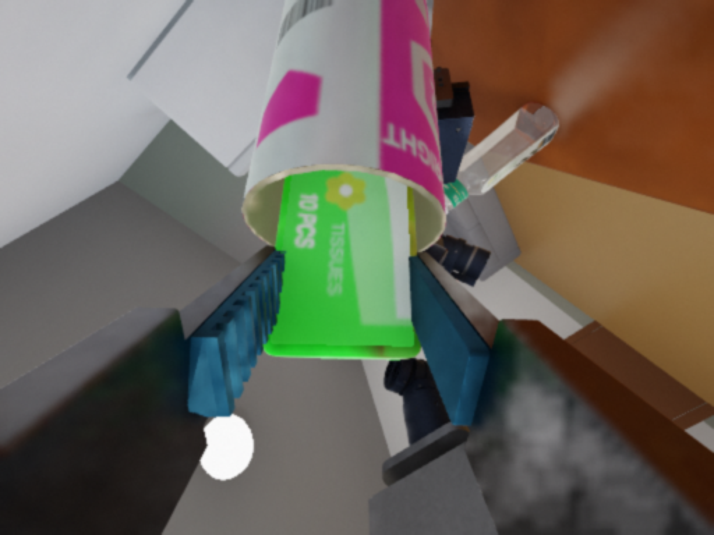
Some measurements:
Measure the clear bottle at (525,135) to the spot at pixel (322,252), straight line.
About 434 mm.
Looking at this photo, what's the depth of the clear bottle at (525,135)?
About 380 mm.
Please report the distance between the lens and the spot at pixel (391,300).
About 77 mm.
